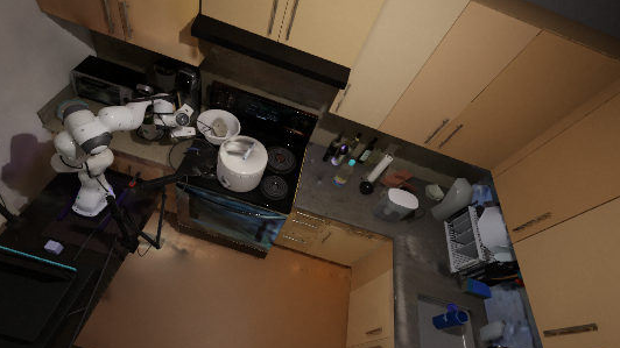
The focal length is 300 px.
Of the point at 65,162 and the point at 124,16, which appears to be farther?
the point at 124,16

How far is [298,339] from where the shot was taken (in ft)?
7.693

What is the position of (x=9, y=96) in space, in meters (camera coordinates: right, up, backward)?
(-1.574, 0.410, -1.451)

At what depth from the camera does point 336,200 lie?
210.5 centimetres

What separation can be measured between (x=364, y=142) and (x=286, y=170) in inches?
25.35

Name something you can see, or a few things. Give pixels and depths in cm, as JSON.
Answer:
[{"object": "drawer", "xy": [307, 227], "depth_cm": 224.8}, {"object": "cabinet door", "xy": [409, 2], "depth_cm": 120.0}, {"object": "laptop", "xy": [20, 282], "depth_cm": 128.2}]

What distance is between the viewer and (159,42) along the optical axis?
1.503 metres

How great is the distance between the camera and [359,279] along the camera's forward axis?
2.444 m

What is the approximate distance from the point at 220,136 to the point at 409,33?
1266 millimetres

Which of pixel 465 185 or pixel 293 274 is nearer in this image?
pixel 465 185

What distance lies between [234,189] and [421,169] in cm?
147.8

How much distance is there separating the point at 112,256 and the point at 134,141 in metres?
0.729

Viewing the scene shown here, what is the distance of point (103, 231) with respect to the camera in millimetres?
1611

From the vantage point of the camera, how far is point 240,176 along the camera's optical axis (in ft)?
5.453

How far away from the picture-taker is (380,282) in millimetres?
2106

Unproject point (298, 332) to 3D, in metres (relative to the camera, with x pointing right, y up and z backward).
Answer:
(-0.093, -1.234, -2.372)

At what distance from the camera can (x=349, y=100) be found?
162.4 cm
